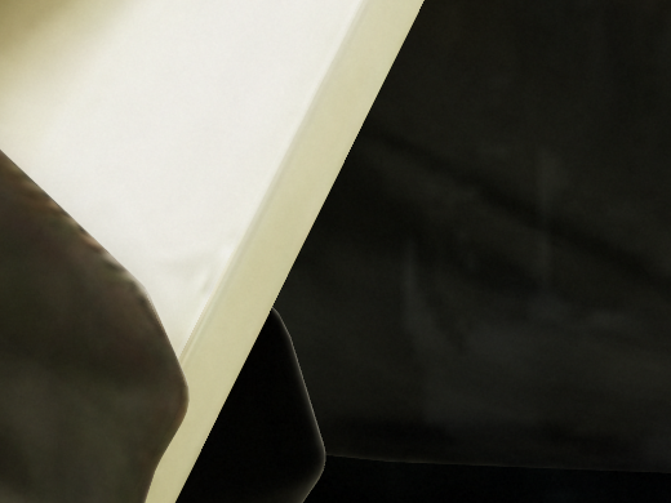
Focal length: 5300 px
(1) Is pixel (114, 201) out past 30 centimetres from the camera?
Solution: Yes
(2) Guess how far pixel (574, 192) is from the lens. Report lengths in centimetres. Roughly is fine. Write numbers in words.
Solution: Eighty-eight centimetres
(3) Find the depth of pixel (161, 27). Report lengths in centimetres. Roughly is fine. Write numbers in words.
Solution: Sixty-four centimetres
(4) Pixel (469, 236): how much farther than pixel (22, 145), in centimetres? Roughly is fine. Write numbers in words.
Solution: Twenty-eight centimetres
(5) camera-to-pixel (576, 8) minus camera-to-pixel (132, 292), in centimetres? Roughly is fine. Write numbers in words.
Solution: Twenty-six centimetres
